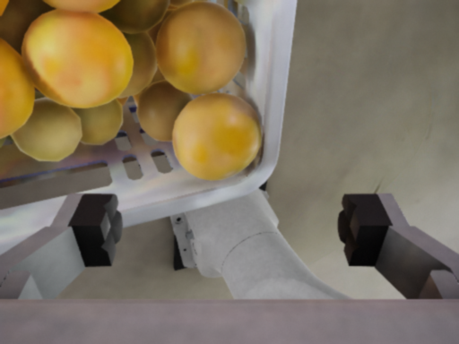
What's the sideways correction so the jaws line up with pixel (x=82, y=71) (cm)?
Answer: Left by 8.1 cm.
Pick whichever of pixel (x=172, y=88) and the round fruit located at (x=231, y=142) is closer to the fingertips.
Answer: The round fruit located at (x=231, y=142).
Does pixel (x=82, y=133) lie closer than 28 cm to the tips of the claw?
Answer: Yes.
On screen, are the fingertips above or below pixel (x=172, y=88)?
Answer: Below.
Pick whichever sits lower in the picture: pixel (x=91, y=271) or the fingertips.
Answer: Pixel (x=91, y=271).
